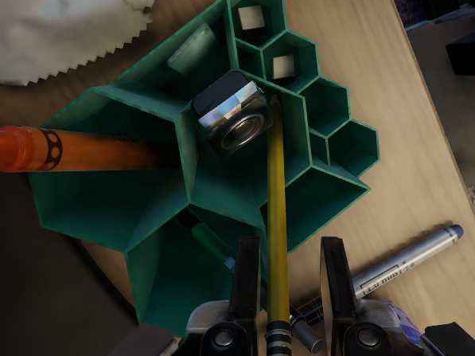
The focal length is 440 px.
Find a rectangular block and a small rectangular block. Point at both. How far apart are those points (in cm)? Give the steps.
Rectangular block: at (184, 60), depth ~ 20.2 cm
Small rectangular block: at (286, 68), depth ~ 23.4 cm
Difference across the image ~ 4.8 cm
Depth difference = 23.4 - 20.2 = 3.2 cm
Total distance = sqrt(difference across the image**2 + depth difference**2) = sqrt(4.8**2 + 3.2**2) = 5.8 cm
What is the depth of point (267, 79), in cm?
23.9
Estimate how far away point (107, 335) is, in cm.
23.2
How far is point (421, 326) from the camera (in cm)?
28.4
